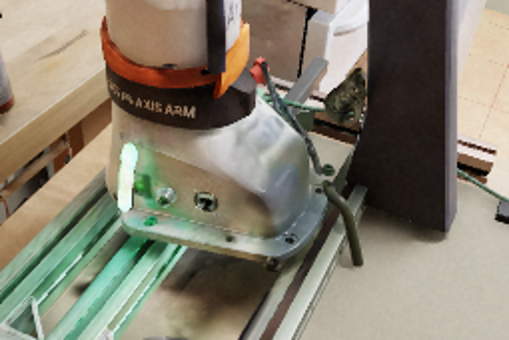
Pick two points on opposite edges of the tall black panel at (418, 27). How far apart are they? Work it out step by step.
Physical size: about 8.4 cm
Edges: (367, 27), (458, 28)
Size in the image = sqrt((458 - 367)^2 + (28 - 27)^2) = 91 px
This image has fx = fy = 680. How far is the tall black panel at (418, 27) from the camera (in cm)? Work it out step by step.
Distance from the camera = focal length * physical size / size in the image = 680 * 8.4 / 91 = 62.8 cm
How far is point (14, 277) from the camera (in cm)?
59.7
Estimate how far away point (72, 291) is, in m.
0.636
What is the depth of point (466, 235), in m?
0.762
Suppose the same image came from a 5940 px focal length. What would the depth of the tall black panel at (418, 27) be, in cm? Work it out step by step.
Distance from the camera = focal length * physical size / size in the image = 5940 * 8.4 / 91 = 548.3 cm
